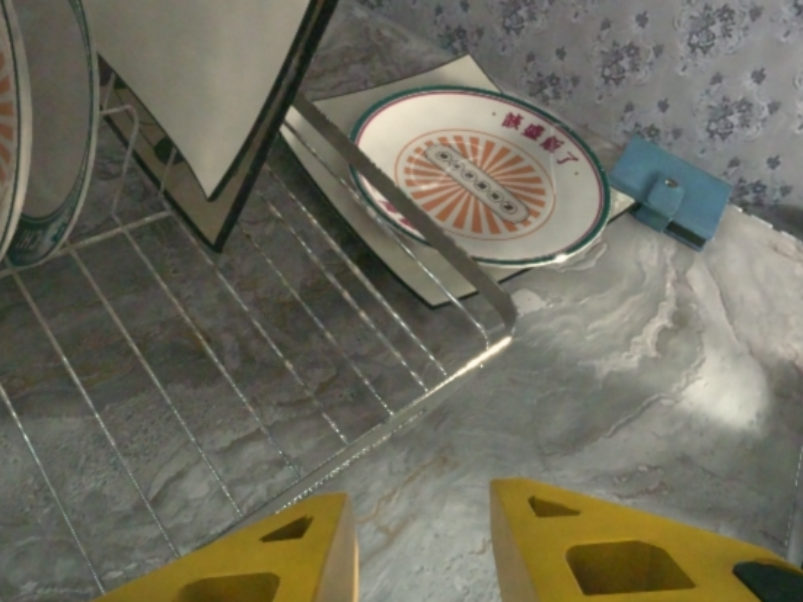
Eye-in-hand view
Side of the wire dish rack at pixel 344,459 with respect to the end effector: left or right?
(A) left (B) right
(A)
Figure out the distance from the fingertips to the point at 133,547.
(A) 526 mm (B) 263 mm
(B)
Lateral shift needed to align the end effector with the point at 177,115?
(A) right by 116 mm (B) left by 116 mm
(B)
I need the approach-axis distance from the fingertips to the wire dish rack at pixel 344,459.
(A) 19 mm (B) 116 mm (C) 63 mm (D) 34 mm
(B)
The point at 177,115: how far in front of the fingers, along the direction the hand points?
(A) 267 mm (B) 158 mm (C) 452 mm (D) 93 mm
(A)
